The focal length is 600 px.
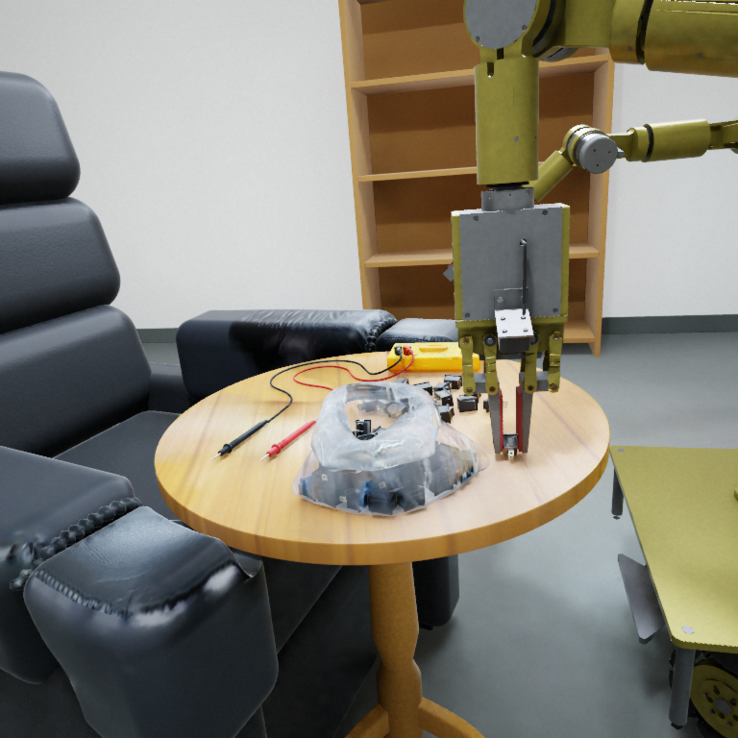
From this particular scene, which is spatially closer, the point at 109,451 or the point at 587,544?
the point at 109,451

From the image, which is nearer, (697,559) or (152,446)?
(697,559)

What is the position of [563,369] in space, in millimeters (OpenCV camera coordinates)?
(779, 2, 2401)

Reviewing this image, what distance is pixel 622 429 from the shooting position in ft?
6.09

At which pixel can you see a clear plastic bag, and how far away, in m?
(407,461), 0.454 m

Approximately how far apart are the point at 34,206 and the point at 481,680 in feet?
3.65

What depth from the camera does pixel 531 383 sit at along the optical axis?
0.52 meters

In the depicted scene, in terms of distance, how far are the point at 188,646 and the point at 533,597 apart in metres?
0.93

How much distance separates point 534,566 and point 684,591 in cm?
53.4

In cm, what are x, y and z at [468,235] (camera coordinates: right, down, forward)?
(8.0, -10.7, 48.1)

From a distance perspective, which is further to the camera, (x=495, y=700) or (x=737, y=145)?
(x=737, y=145)

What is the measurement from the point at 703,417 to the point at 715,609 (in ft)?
4.39

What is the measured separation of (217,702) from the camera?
1.439 ft

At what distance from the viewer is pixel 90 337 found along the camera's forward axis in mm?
1073

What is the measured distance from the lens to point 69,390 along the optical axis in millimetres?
1021

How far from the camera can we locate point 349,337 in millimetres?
949

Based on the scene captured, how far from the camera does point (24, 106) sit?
3.301ft

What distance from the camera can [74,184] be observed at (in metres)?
1.10
